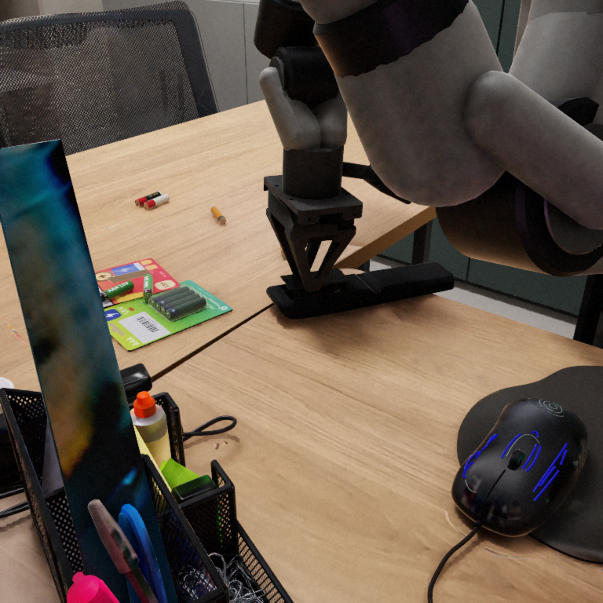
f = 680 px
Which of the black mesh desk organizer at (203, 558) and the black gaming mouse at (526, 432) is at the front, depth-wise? the black mesh desk organizer
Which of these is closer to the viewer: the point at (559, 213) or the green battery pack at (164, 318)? the point at (559, 213)
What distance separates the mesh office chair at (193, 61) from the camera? about 144.8 centimetres
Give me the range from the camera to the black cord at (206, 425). about 53.4 centimetres
